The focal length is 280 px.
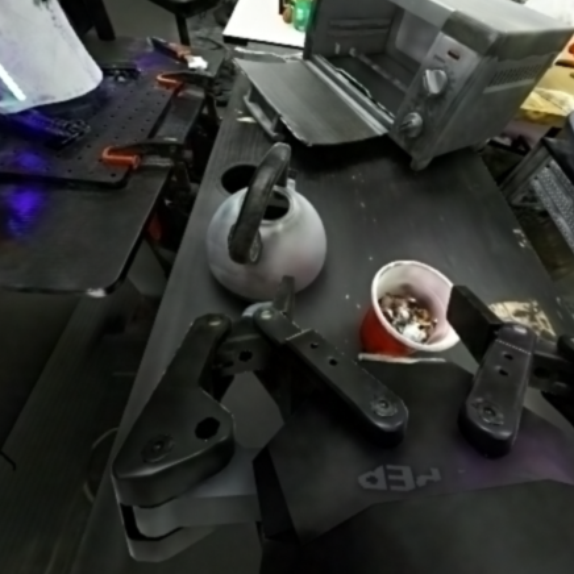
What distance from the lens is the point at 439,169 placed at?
0.448 metres

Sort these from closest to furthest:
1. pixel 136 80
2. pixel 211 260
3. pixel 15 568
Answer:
pixel 211 260, pixel 136 80, pixel 15 568

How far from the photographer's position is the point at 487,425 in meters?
0.065

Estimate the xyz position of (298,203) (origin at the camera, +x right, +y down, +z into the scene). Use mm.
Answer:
(16, -92, 276)

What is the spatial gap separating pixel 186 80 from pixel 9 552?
1.121 m

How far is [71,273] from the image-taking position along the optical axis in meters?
0.323

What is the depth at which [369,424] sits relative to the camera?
0.068 m

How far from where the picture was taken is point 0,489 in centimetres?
90.9

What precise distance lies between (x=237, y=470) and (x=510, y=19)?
55.2cm

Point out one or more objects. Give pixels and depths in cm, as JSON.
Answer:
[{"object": "grey kettle", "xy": [286, 225], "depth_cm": 26.4}, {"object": "grey mini oven", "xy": [464, 100], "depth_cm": 32.2}, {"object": "orange handled clamp", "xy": [165, 148], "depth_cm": 36.4}]

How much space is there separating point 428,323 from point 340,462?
0.212m

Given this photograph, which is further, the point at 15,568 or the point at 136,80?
the point at 15,568

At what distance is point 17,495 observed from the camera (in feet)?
2.966

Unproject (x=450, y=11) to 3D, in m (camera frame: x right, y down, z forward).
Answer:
(0.218, -0.367, 0.284)

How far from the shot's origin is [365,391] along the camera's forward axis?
75 millimetres

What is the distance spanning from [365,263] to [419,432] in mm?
299

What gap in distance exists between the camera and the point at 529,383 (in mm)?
106

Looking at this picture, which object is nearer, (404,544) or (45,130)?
(404,544)
